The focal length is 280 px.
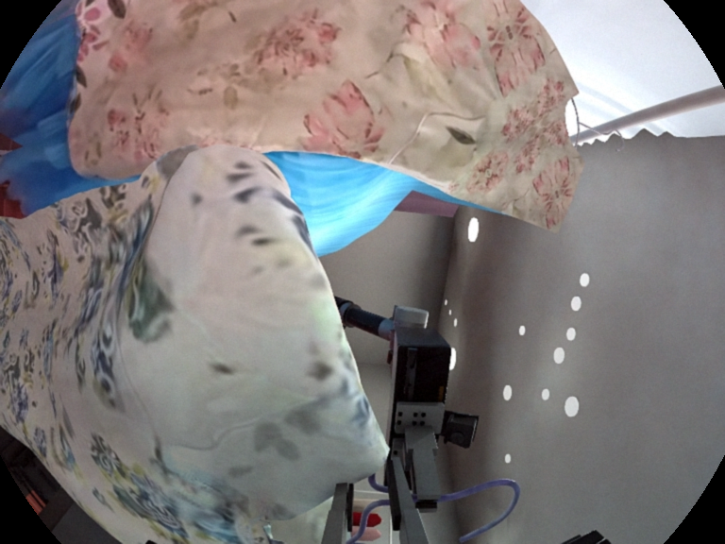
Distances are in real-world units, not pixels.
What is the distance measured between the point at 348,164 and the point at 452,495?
0.34 metres

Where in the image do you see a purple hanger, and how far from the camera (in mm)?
(455, 497), 121 mm

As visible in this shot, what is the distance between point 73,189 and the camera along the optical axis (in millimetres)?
305

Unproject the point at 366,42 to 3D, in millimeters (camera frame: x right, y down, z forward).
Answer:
(5, -280, 260)

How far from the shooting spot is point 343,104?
28.3 cm

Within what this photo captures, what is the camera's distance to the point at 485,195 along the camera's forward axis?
332mm

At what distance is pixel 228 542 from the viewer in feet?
0.35

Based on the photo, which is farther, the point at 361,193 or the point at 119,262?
the point at 361,193

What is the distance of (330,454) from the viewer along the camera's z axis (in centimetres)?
10.9

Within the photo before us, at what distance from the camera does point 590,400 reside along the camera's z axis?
113.7cm

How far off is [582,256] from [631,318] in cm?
58.9

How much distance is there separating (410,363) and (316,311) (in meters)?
0.12

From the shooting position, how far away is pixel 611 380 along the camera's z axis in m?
1.01

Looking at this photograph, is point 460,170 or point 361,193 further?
point 361,193

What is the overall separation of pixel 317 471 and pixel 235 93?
378mm

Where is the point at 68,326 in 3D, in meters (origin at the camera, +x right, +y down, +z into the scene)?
(-0.252, 0.046, 0.140)

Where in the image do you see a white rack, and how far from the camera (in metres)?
[636,119], 0.258 metres

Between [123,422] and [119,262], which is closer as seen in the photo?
[123,422]

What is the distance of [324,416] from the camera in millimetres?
112
